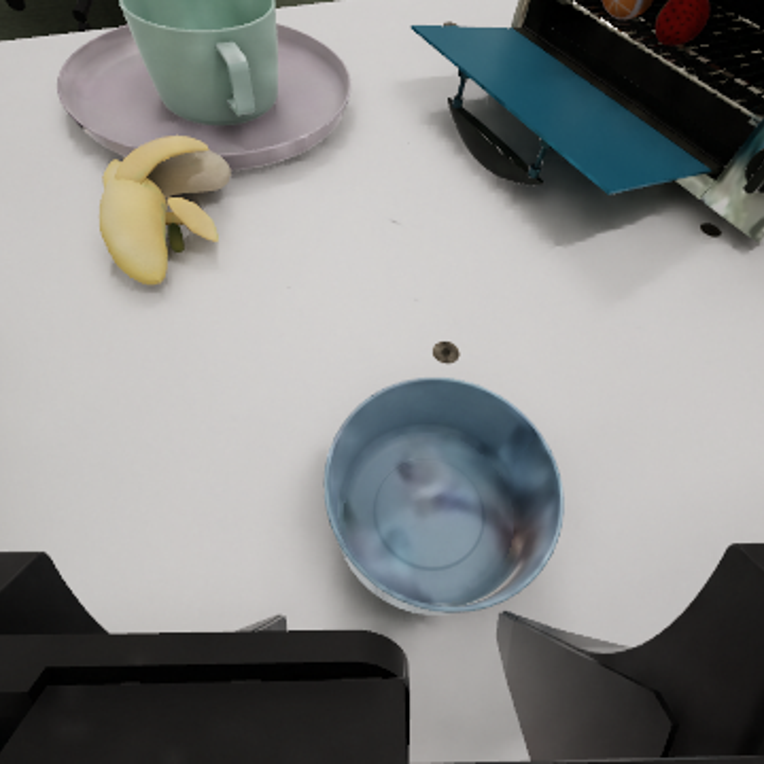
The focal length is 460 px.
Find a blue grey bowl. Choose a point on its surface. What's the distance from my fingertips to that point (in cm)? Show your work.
Where the fingertips would meet: at (392, 624), depth ~ 15.0 cm
Blue grey bowl: at (461, 527), depth ~ 25.5 cm
Ahead = object depth - fingertip depth = 25.5 - 15.0 = 10.5 cm
Right of the fingertips ~ 3.6 cm
Down from the fingertips ~ 0.2 cm
Total distance = sqrt(ahead**2 + right**2 + down**2) = sqrt(10.5**2 + 3.6**2 + 0.2**2) = 11.1 cm
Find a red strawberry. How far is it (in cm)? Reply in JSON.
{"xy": [688, 15], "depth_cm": 42.7}
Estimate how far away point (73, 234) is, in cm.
34.9
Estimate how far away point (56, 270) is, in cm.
32.9
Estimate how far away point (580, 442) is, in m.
0.296
